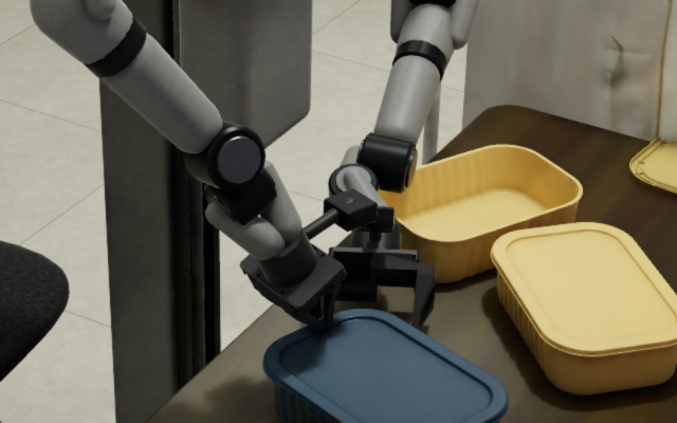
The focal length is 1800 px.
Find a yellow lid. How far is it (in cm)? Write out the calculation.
Location: (559, 276)
Edges: (515, 298), (664, 280)
Apparent span = √((664 - 515)² + (298 - 280)²) = 150 px
True span ≈ 17.3 cm
Depth = focal length · true span / apparent span = 1800 · 17.3 / 150 = 207.6 cm
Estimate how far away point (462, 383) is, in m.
1.82
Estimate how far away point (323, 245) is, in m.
3.57
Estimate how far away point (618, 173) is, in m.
2.35
